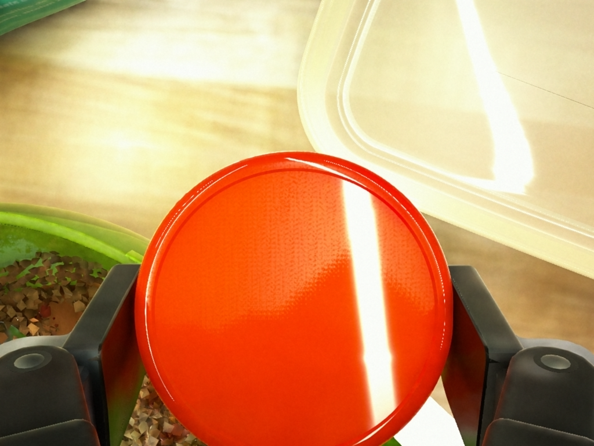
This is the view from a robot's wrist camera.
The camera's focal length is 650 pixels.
**Question:** For this image, determine the depth of the spot at x=543, y=341.
**Answer:** I'd say 10.7 cm.

**Question:** For this image, determine the depth of the spot at x=239, y=196.
**Answer:** I'd say 12.1 cm.

**Question:** For this image, determine the depth of the spot at x=96, y=360.
**Answer:** I'd say 9.9 cm.

**Question:** For this image, determine the depth of the spot at x=464, y=344.
**Answer:** I'd say 11.2 cm.

**Question:** For this image, determine the depth of the spot at x=161, y=245.
**Answer:** I'd say 12.0 cm.

**Question:** For this image, determine the depth of the spot at x=315, y=308.
**Answer:** I'd say 12.1 cm.

**Question:** The spot at x=175, y=215 — depth?
**Answer:** Approximately 12.0 cm.

